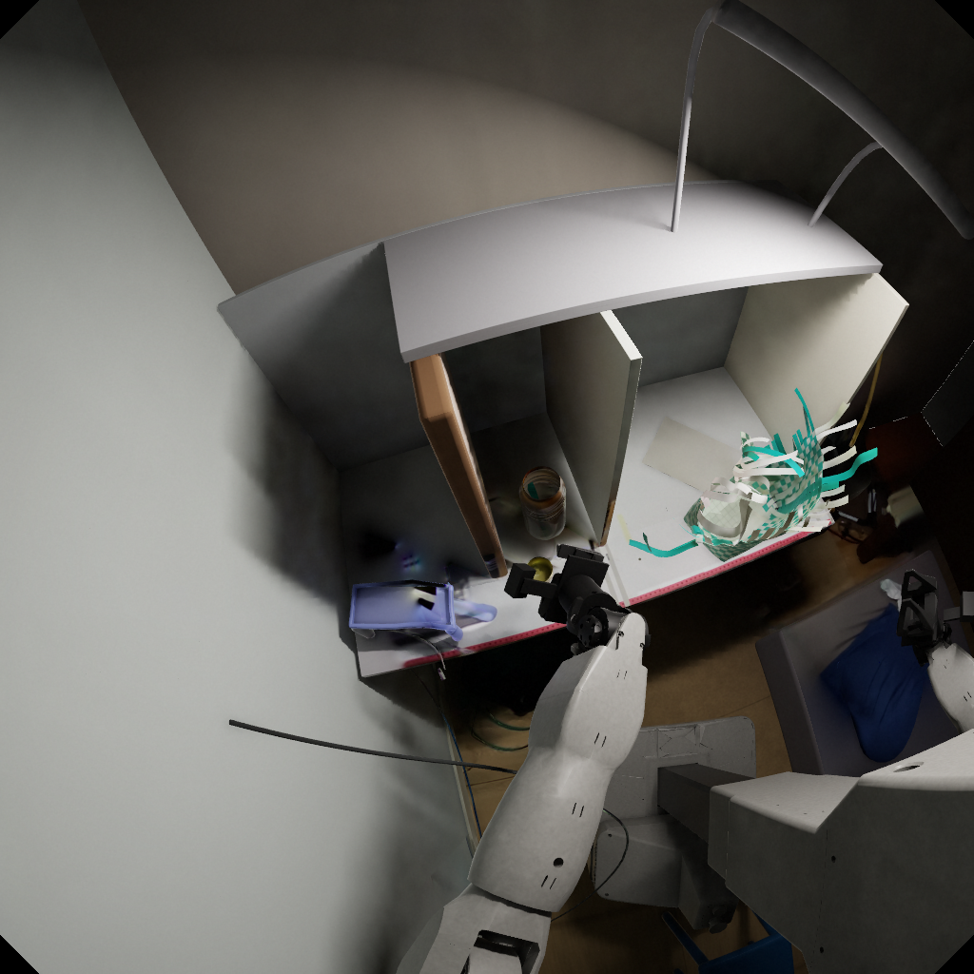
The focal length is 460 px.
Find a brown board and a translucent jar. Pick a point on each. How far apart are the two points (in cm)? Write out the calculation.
Brown board: at (438, 427), depth ≈ 46.3 cm
Translucent jar: at (541, 522), depth ≈ 84.1 cm
Difference in the image plane ≈ 19.8 cm
Depth difference = 84.1 − 46.3 = 37.8 cm
Total distance = √(difference in the image plane² + depth difference²) = √(19.8² + 37.8²) = 42.7 cm
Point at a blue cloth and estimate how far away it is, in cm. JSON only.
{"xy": [890, 672], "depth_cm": 99.6}
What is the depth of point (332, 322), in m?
0.724
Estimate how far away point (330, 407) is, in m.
0.895
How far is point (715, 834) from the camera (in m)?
0.528
